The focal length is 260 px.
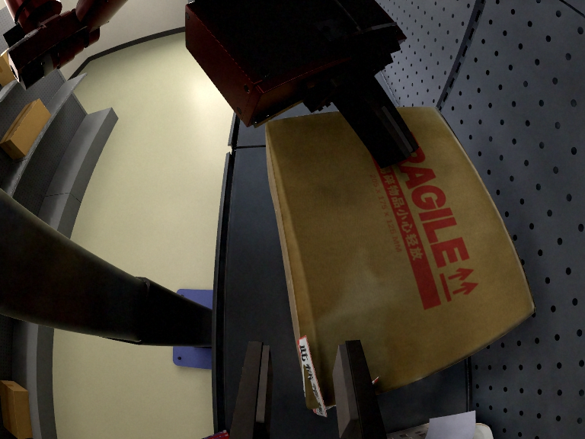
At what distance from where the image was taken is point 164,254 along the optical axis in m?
1.382

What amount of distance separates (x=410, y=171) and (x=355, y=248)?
3.14 inches

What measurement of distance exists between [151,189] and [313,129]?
1.719m

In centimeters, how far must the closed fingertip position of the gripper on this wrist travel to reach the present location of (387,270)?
7.4

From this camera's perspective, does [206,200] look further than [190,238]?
Yes

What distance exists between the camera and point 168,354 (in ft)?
3.699

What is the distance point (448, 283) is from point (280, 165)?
14.1cm

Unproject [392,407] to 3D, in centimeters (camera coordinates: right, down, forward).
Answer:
(10.4, 19.6, 20.4)

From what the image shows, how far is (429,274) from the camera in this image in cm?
14.4

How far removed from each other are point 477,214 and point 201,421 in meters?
1.442

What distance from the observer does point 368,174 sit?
7.06 inches

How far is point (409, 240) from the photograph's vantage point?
15.5 cm

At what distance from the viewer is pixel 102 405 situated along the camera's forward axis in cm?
93.7

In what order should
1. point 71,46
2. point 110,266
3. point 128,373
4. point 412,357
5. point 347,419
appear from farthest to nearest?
point 128,373 > point 110,266 > point 71,46 > point 412,357 > point 347,419

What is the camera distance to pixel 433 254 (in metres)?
0.150

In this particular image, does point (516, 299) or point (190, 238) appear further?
point (190, 238)

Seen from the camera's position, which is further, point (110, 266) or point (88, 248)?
point (88, 248)

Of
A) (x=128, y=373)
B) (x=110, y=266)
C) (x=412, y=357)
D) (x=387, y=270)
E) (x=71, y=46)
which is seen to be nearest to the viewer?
(x=412, y=357)

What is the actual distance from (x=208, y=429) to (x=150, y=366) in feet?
1.502

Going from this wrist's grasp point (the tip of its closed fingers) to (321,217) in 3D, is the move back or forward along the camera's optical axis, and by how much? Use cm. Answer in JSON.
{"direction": "forward", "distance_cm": 5.7}

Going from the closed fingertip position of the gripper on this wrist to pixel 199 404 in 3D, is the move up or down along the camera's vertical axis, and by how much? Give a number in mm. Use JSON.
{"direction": "down", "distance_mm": 874}

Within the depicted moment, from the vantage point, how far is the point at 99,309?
1.154 ft

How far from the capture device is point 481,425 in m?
0.130

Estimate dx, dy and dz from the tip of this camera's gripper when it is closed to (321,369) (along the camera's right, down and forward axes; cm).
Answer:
(1.0, 1.4, 1.3)

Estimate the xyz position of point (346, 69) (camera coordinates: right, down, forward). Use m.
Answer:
(0.034, -0.094, 0.140)

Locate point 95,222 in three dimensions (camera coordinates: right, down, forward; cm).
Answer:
(-142.2, 2.5, 147.8)

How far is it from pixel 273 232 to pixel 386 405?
9.13 inches
